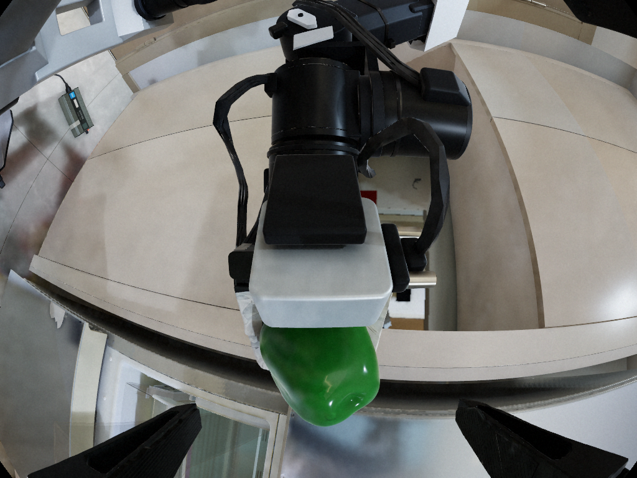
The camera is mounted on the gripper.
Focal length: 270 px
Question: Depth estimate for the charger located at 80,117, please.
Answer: Around 74.0 centimeters

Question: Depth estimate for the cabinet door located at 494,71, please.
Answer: Around 55.7 centimeters

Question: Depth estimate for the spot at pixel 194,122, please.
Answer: Around 66.8 centimeters

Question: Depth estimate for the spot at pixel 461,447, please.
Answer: Around 17.2 centimeters

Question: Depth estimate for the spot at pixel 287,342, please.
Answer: Around 14.3 centimeters

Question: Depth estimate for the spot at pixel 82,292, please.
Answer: Around 47.1 centimeters

